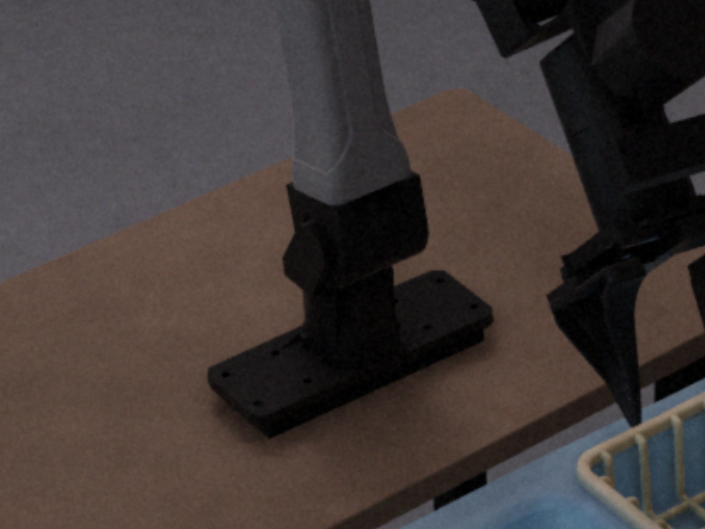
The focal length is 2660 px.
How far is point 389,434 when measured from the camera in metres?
1.79

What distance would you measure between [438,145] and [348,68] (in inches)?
15.83

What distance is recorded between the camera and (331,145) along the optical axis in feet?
5.60

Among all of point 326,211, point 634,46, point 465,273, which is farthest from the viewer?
point 465,273

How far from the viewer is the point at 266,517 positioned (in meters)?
1.73

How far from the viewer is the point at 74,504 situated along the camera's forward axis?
1746mm

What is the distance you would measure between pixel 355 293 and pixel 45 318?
260 millimetres

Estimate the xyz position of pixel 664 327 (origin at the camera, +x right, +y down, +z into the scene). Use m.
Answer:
(0.221, 0.044, 1.874)

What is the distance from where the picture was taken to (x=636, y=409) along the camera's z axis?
1456mm

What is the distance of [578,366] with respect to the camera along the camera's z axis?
6.041 ft

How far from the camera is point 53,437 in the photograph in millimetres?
1805

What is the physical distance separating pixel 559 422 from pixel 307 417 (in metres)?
0.17

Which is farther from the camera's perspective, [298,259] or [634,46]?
[298,259]

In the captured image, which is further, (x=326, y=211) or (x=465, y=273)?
(x=465, y=273)

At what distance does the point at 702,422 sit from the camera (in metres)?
1.61

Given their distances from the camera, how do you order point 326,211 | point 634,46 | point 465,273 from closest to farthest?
point 634,46
point 326,211
point 465,273

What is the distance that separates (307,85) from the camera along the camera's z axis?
1.71 m

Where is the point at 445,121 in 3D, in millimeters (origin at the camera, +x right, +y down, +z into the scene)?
(74, -114, 2114)

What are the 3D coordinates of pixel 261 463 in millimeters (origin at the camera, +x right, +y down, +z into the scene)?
(-61, 132, 1771)

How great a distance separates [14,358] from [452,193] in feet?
1.20

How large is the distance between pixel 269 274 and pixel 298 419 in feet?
0.60

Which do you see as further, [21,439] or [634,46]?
[21,439]

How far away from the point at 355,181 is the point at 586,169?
0.30 metres
